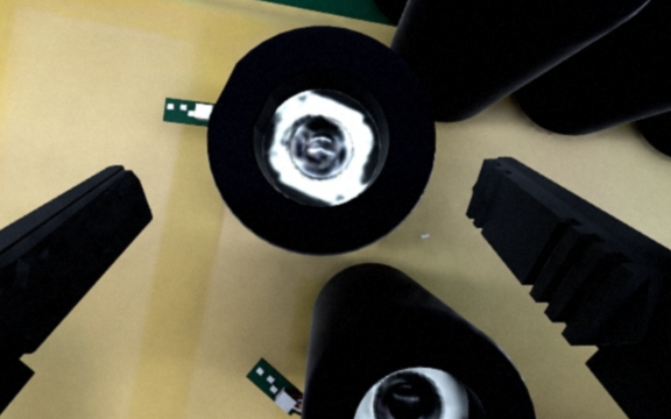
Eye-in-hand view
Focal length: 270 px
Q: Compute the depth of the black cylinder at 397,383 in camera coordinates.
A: 11.6 centimetres
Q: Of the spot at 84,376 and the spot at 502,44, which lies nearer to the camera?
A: the spot at 502,44
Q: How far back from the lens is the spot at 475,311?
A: 21.0 centimetres
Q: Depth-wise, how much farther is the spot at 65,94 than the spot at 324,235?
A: 9.5 centimetres
